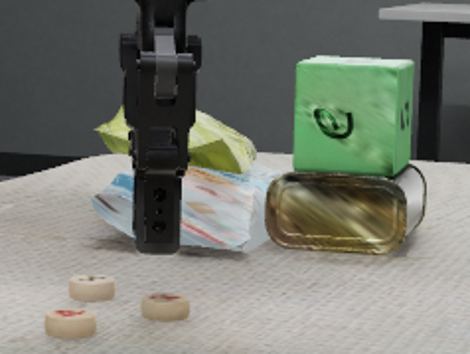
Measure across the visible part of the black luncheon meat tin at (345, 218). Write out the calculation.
Real span ≈ 5.0 cm
Opposite edges: (343, 174), (348, 253)
Span in pixels = √((348 - 343)² + (253 - 174)²) = 79 px
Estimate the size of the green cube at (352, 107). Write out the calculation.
Real span ≈ 7.6 cm
Opposite edges: (350, 173), (355, 57)
Span in pixels = √((355 - 350)² + (173 - 57)²) = 116 px
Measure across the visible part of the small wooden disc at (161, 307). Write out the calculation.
Real span ≈ 2.5 cm
Opposite edges: (140, 307), (189, 307)
Span in pixels = 189 - 140 = 49 px
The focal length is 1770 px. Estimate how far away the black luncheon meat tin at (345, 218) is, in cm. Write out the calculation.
Distance from the camera = focal length · real span / span in pixels = 1770 · 5.0 / 79 = 112.0 cm
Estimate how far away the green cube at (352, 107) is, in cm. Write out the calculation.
Distance from the camera = focal length · real span / span in pixels = 1770 · 7.6 / 116 = 116.0 cm
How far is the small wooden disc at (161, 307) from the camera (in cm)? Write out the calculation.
Distance from the camera = focal length · real span / span in pixels = 1770 · 2.5 / 49 = 90.3 cm
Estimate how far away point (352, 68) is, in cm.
110.4
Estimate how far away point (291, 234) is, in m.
1.123
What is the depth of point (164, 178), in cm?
86.3
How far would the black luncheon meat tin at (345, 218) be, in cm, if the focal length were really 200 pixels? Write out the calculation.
Distance from the camera = focal length · real span / span in pixels = 200 · 5.0 / 79 = 12.7 cm
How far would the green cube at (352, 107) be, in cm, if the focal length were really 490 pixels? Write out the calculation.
Distance from the camera = focal length · real span / span in pixels = 490 · 7.6 / 116 = 32.1 cm
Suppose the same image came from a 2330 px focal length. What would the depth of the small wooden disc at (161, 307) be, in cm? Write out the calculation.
Distance from the camera = focal length · real span / span in pixels = 2330 · 2.5 / 49 = 118.9 cm
